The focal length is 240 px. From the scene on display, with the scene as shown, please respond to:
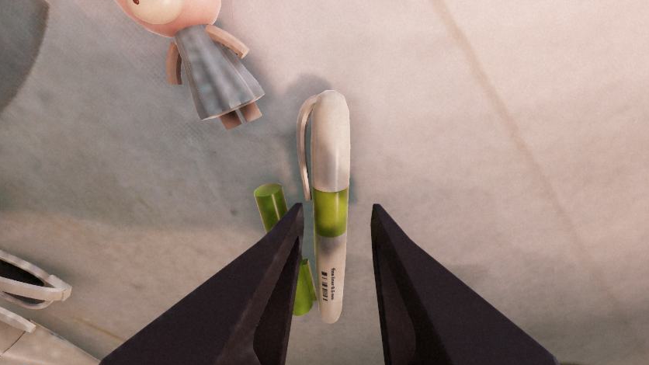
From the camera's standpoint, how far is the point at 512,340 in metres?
0.041

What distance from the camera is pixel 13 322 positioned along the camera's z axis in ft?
0.483

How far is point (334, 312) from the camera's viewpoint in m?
0.142

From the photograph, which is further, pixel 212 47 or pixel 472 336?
pixel 212 47

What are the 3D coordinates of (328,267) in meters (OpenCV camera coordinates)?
(0.004, 0.044, 0.124)

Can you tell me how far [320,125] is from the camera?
9.2cm

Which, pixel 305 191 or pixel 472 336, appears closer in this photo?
pixel 472 336

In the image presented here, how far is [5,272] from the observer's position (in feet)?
0.517

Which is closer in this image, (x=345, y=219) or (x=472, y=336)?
(x=472, y=336)

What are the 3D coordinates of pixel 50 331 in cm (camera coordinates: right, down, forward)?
(-18.1, 9.9, 18.2)

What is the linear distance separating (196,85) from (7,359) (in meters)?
0.210

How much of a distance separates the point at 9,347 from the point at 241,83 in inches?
8.54

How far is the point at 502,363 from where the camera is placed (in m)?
0.038

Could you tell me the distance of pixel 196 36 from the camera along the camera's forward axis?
79 mm

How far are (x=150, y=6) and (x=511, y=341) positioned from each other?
0.378 feet

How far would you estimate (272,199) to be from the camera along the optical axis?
0.112m
